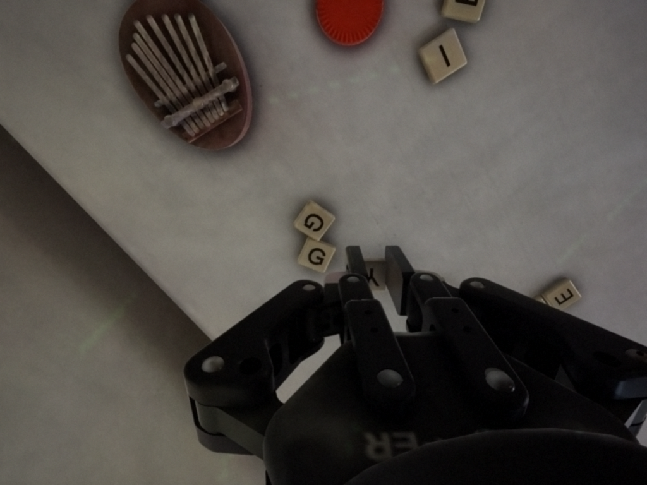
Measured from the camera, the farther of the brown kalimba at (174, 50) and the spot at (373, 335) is the brown kalimba at (174, 50).
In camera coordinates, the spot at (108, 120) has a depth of 18 cm.
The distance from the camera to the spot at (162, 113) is 16 cm.
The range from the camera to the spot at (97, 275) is 24 cm.
